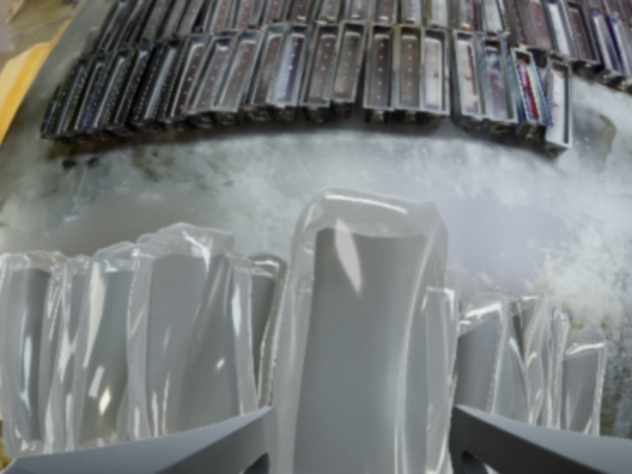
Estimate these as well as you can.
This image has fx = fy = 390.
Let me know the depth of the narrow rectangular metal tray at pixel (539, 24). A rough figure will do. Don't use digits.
forty-two centimetres
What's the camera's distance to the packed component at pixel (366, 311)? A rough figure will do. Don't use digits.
nine centimetres
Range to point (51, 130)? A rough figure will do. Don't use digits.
forty-two centimetres
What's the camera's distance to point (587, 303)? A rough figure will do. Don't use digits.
thirty-three centimetres
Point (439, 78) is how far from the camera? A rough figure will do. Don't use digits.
forty centimetres
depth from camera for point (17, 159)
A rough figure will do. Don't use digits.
forty-six centimetres
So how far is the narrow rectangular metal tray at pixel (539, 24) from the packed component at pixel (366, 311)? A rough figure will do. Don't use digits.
fifty-four centimetres
